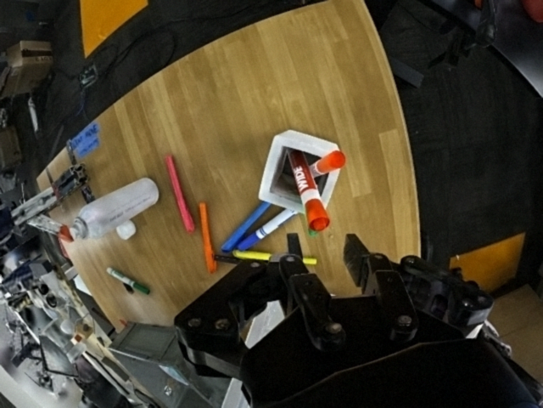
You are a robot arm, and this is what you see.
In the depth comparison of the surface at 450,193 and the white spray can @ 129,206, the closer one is the white spray can @ 129,206.
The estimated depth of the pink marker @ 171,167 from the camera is 0.350 m.
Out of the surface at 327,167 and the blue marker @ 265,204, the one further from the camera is the blue marker @ 265,204.
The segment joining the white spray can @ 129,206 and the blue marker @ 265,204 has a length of 0.203 m.
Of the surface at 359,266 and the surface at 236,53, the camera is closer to the surface at 359,266.
